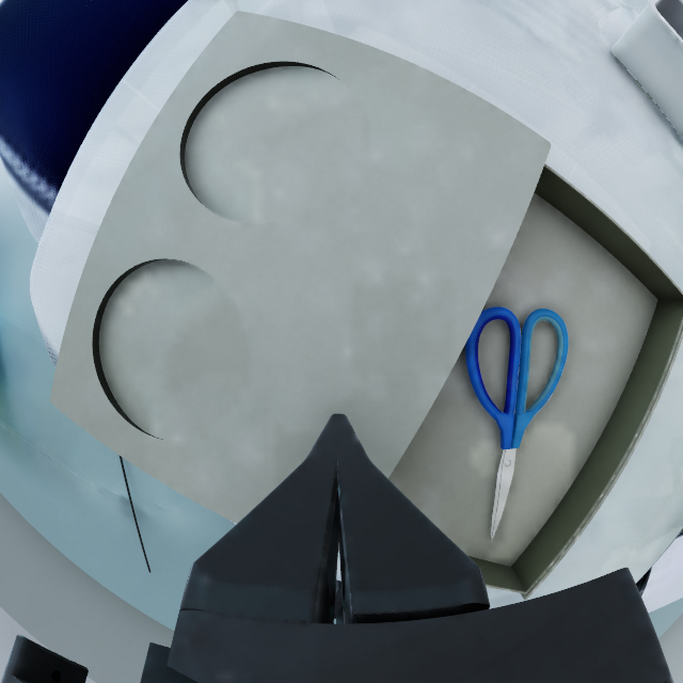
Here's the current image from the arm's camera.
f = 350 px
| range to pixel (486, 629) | 3.2 cm |
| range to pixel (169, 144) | 13.4 cm |
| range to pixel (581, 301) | 18.2 cm |
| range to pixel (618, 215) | 17.8 cm |
